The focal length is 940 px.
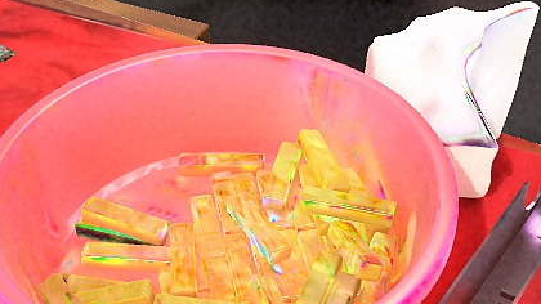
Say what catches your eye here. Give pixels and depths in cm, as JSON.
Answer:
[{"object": "black housing", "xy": [506, 276], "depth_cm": 36.1}, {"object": "translucent block", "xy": [228, 161], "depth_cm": 40.2}]

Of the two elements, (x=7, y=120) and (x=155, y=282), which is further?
(x=7, y=120)

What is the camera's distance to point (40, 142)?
36.9cm

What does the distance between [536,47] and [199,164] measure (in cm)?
60.8

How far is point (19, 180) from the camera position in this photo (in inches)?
14.05

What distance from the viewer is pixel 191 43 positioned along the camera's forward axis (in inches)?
19.48

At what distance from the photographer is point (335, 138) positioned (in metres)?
0.40

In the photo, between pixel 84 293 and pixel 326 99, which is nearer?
pixel 84 293

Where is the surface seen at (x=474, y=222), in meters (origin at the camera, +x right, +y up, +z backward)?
(0.083, -0.029, -0.387)

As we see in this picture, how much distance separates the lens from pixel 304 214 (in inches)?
14.86

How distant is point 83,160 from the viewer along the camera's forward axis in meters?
0.39

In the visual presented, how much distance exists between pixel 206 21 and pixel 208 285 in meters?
0.65

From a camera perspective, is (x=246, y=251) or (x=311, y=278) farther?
(x=246, y=251)

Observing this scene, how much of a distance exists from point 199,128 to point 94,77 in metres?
0.05

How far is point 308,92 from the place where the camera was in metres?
0.40

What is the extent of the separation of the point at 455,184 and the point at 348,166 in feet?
0.23

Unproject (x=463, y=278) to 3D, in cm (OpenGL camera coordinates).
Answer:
(6.6, -4.4, -32.6)

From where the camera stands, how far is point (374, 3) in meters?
0.99
